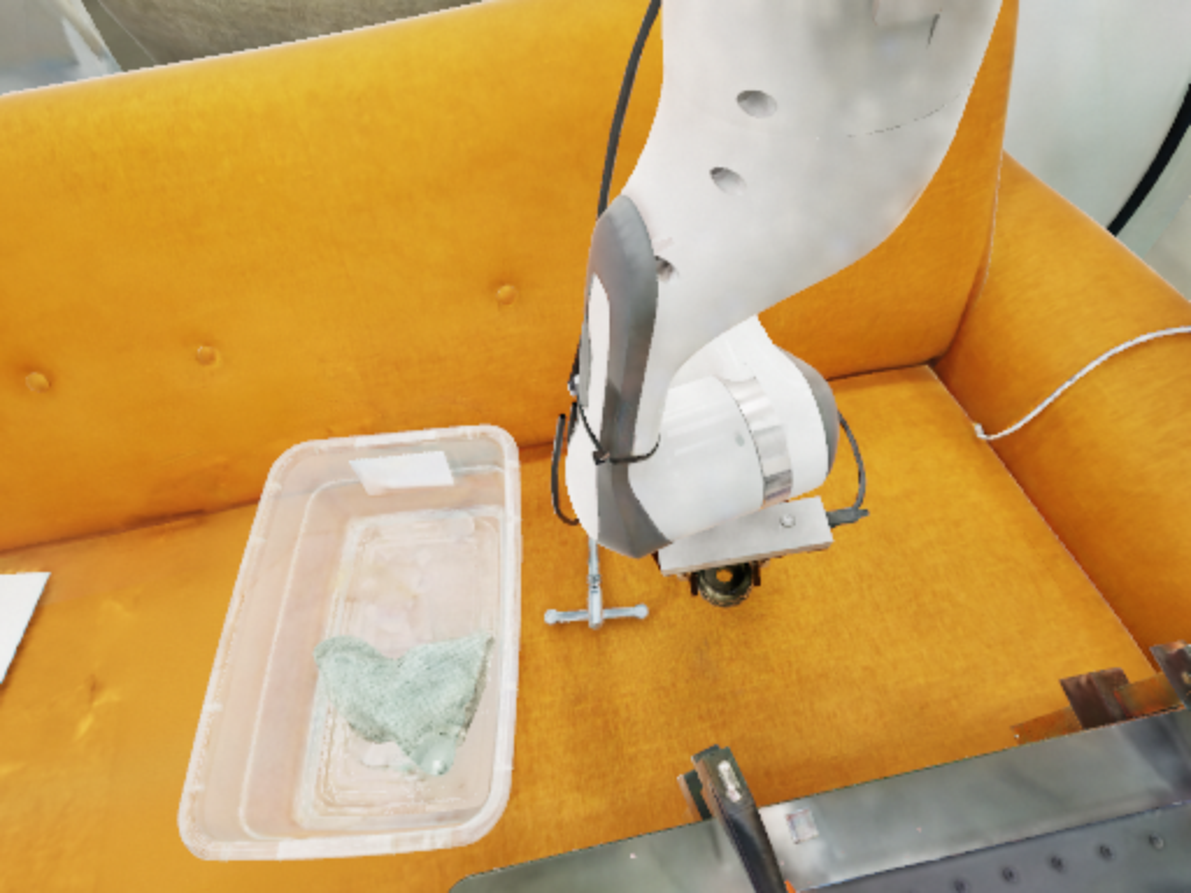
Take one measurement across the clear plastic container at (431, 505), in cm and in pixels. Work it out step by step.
Actual span ≈ 40.9 cm
Opposite edges: (348, 437), (348, 855)
Span in the image = 855 - 437 = 418 px
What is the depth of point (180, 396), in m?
0.777
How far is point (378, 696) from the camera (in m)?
0.668
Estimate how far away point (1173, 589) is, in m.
0.677
